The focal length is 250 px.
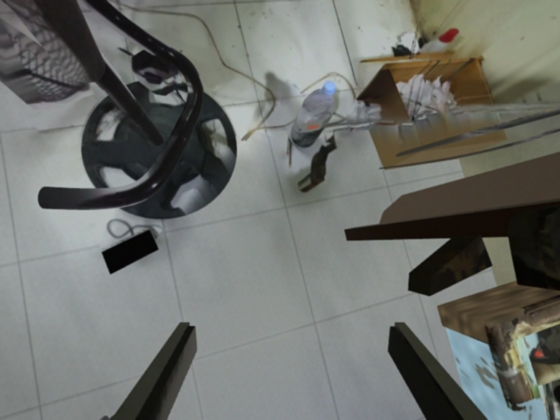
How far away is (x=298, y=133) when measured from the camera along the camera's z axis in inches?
31.20

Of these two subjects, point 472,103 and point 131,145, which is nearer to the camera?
point 131,145

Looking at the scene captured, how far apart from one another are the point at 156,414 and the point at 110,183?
2.740ft

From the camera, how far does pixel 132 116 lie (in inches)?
21.93

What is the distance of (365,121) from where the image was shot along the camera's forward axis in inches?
35.18

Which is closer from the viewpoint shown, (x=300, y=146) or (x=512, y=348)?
(x=512, y=348)

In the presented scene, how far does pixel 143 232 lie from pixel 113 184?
169 mm

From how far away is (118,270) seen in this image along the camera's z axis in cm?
72.8

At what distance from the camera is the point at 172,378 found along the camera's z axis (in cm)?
8.3

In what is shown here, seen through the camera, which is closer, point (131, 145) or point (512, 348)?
point (512, 348)

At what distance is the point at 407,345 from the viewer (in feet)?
0.310

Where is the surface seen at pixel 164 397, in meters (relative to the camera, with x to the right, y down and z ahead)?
(-0.036, 0.058, 0.077)

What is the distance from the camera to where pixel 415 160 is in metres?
0.844

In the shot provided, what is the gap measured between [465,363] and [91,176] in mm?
931

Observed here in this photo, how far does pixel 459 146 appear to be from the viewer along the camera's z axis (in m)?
0.769

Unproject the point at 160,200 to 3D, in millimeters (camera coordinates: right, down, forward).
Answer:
(-366, -28, 764)
